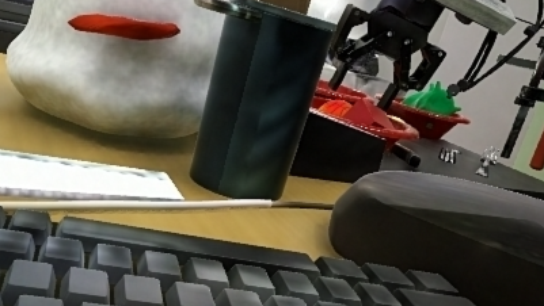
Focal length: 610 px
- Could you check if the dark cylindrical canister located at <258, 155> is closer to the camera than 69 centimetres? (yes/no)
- Yes.
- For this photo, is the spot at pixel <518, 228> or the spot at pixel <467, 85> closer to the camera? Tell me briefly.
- The spot at pixel <518, 228>, it seems.
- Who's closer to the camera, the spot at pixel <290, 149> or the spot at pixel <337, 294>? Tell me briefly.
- the spot at pixel <337, 294>
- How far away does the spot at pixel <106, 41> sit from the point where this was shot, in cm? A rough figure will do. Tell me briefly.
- It's about 42 centimetres away.
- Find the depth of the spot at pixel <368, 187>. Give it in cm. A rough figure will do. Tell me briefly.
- The camera is 36 centimetres from the spot at pixel <368, 187>.
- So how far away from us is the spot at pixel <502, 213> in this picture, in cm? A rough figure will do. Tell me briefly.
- Around 36 centimetres.
